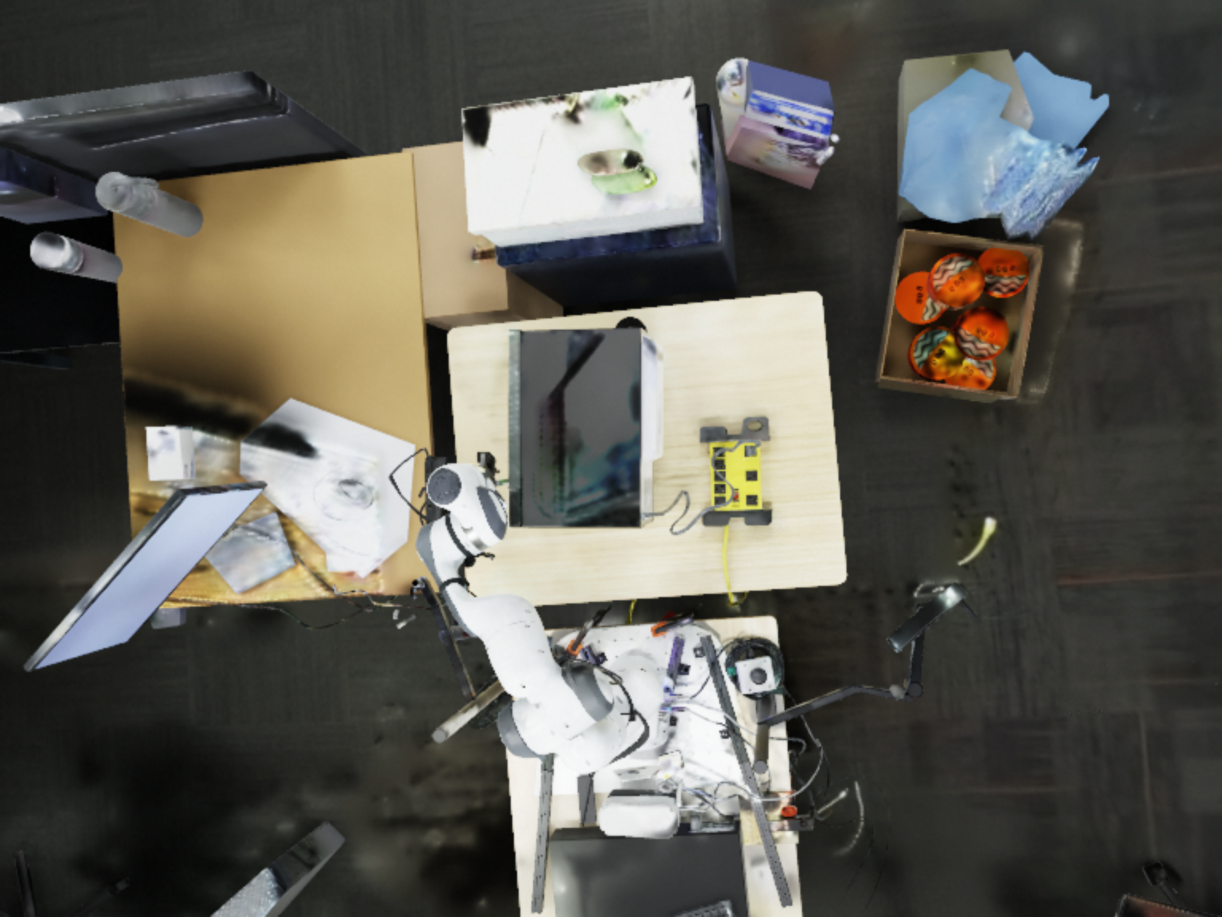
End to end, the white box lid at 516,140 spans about 0.54 metres.
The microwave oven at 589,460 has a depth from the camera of 2.39 metres.
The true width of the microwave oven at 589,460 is 0.35 metres.
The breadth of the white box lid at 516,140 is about 0.29 metres.
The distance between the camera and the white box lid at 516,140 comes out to 2.51 metres.
